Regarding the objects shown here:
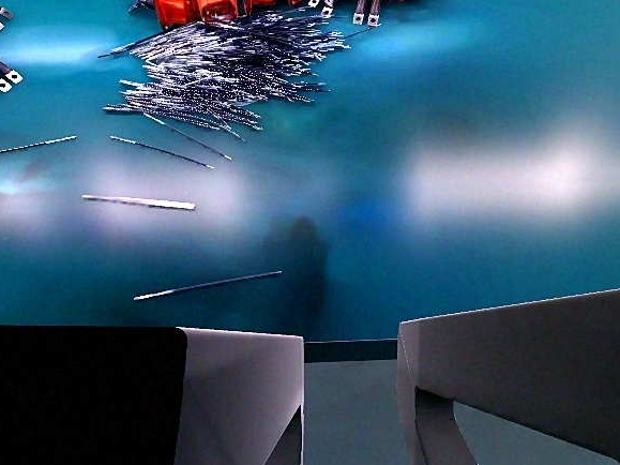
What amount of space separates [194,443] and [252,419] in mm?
13

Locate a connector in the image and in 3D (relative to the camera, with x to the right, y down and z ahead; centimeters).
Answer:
(171, 2), at (-12.7, -21.1, 44.4)

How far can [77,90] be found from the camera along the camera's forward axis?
423 millimetres

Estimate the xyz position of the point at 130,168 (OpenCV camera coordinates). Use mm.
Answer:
(-138, -49, 369)

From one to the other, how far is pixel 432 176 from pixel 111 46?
12.84 inches

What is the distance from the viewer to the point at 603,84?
407 millimetres

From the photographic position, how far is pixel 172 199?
1.148 feet

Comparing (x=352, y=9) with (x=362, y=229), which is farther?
(x=352, y=9)

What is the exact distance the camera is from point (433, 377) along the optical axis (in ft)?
0.20

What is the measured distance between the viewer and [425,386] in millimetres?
65

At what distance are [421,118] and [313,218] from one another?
0.13 meters

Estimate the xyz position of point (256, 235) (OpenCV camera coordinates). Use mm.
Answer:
(-37, 2, 330)

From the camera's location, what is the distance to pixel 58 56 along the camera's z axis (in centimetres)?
45.2

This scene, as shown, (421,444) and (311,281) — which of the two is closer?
(421,444)

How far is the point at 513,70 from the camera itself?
0.42 meters

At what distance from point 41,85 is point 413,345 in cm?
46.3

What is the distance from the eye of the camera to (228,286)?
1.010ft

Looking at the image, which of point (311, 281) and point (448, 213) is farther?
point (448, 213)
